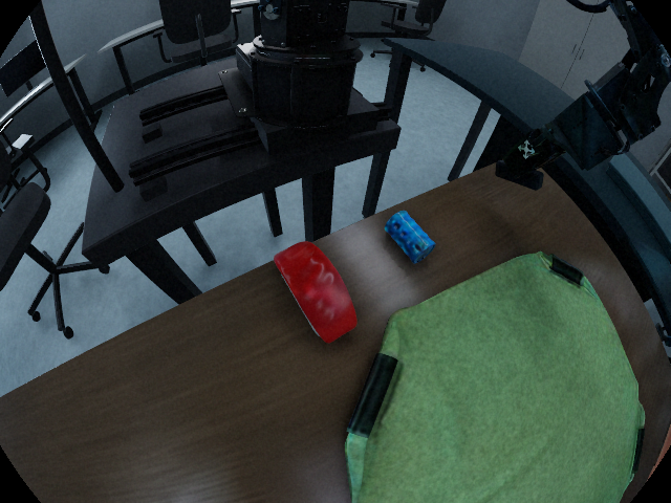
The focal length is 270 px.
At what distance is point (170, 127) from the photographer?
325mm

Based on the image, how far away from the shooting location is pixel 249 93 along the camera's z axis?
0.258m

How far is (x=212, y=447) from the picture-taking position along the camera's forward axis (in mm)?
119

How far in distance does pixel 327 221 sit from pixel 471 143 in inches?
39.44

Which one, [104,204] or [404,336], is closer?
[404,336]

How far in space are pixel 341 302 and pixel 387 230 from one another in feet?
0.244

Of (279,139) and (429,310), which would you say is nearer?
(429,310)

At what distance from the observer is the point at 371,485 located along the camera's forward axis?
0.112 metres

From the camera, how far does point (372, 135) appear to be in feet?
1.058

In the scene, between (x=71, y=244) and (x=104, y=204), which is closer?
(x=104, y=204)

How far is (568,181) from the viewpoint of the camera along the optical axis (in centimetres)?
35.1

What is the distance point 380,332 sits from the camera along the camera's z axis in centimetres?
16.7

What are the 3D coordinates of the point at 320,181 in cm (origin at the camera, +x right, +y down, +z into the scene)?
(-2.4, -10.9, 40.6)

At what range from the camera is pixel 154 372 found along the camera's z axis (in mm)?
139

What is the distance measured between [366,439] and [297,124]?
25.0 centimetres

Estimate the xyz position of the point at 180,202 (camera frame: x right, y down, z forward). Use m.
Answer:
(-0.165, -0.052, 0.249)

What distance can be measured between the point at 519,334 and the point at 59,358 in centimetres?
157.0
